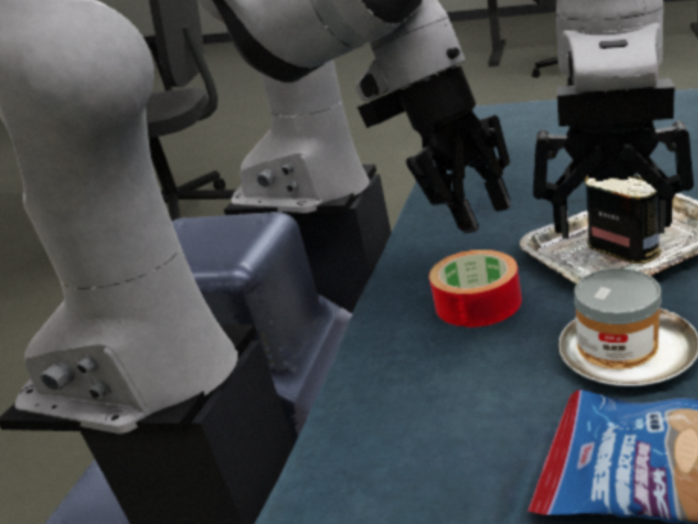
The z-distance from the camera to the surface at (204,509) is 819mm.
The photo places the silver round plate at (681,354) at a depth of 659mm.
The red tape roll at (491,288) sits 768mm from the camera.
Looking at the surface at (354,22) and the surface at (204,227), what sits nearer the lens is the surface at (354,22).
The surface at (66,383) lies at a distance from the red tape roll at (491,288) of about 433mm.
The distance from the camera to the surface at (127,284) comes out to 721mm.
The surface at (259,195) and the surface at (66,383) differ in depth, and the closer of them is the surface at (66,383).
